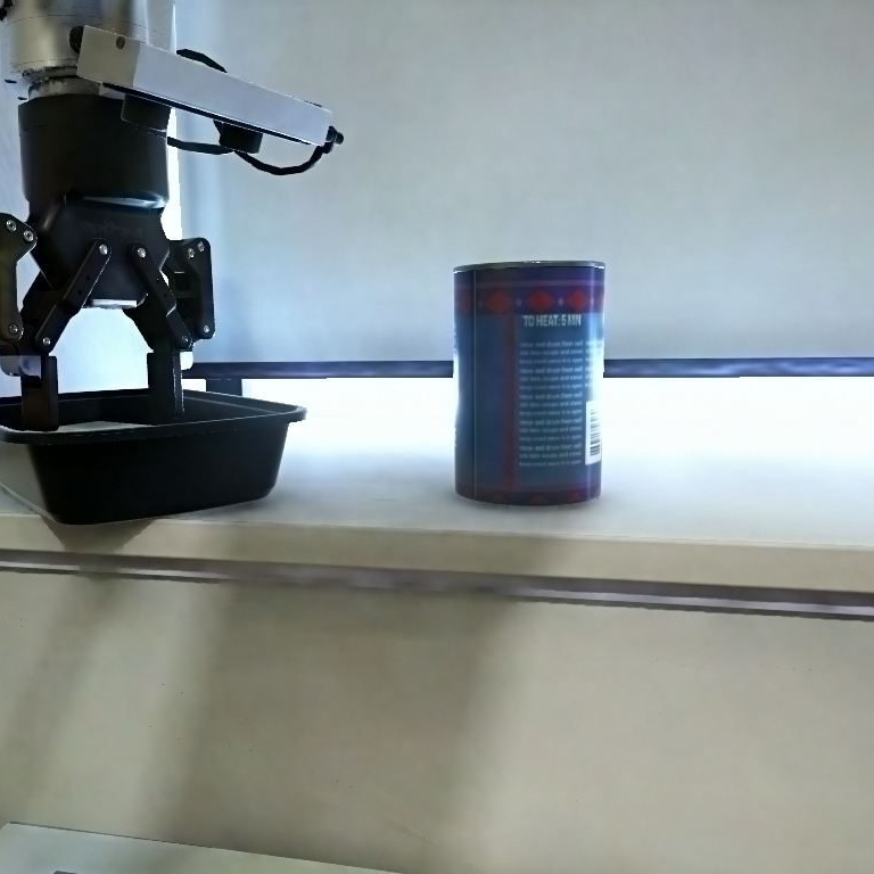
1. So how far is the blue can @ (529, 435) from the black container @ (156, 468)?
The segment joining the blue can @ (529, 435) and the black container @ (156, 468) has a length of 0.172 meters.
2. Depth reading at the black container?
Along the camera's viewing axis, the black container is 0.390 meters out.
3. how wide the blue can is?
The blue can measures 0.071 meters across.
4. The blue can — how long is it?
Measured end to end, the blue can is approximately 0.114 meters.
